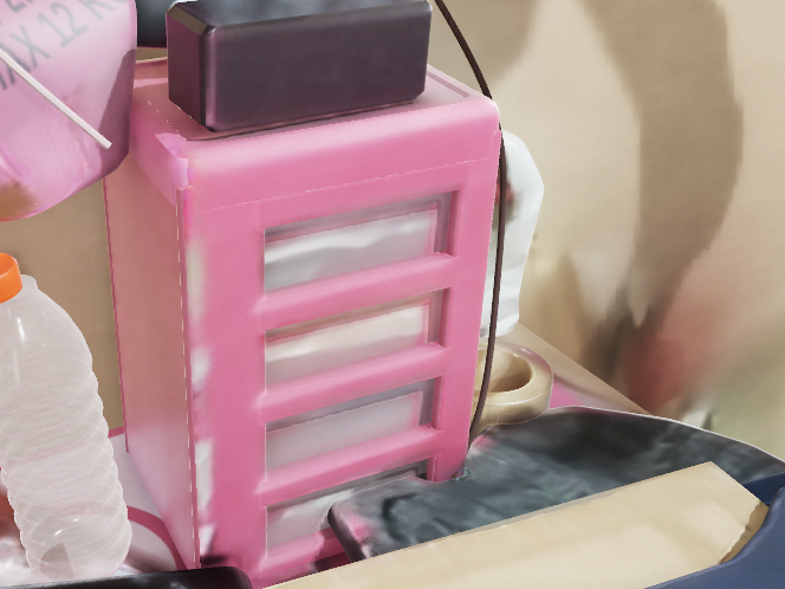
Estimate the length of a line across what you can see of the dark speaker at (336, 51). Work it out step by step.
Actual span ≈ 13.1 cm
Edges: (168, 70), (428, 41)
Apparent span = sqrt((428 - 168)^2 + (70 - 41)^2) = 262 px
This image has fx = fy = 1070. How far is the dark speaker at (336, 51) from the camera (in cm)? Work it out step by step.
Depth = focal length * actual span / apparent span = 1070 * 13.1 / 262 = 53.5 cm
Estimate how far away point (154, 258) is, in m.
0.567
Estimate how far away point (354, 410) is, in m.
0.620
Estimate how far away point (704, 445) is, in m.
0.717
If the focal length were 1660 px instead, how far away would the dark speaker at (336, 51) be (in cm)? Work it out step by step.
Depth = focal length * actual span / apparent span = 1660 * 13.1 / 262 = 83.0 cm
